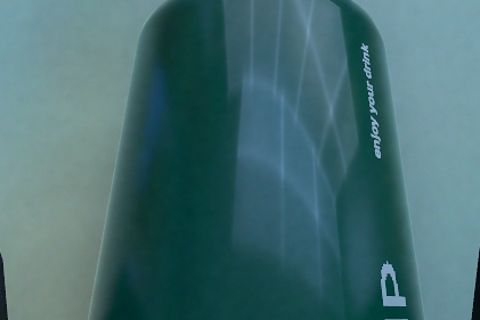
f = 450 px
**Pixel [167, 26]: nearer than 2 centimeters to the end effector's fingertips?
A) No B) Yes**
A

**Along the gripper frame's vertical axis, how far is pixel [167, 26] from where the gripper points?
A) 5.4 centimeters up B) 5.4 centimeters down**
A

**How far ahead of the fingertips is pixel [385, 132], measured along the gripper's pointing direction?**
1.0 centimeters

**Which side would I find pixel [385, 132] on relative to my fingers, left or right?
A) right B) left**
A

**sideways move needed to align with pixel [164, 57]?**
1.6 centimeters left

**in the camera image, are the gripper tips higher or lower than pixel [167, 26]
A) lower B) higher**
A

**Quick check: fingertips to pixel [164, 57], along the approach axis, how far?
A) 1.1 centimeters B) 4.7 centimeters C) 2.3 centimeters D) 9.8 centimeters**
A

